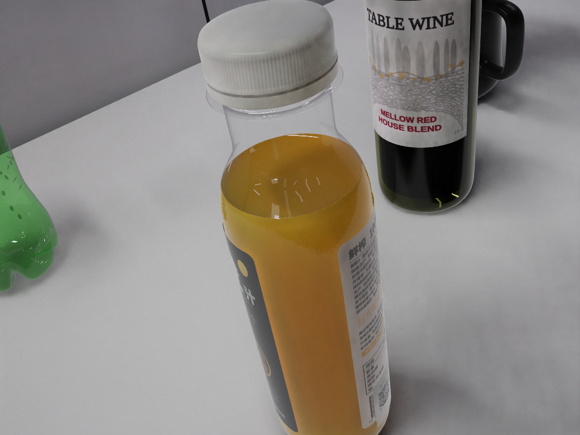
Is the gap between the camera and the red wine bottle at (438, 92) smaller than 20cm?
no

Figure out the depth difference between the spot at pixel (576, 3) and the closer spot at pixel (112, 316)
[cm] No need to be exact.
23

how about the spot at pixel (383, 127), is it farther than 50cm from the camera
no

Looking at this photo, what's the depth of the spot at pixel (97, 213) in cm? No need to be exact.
44

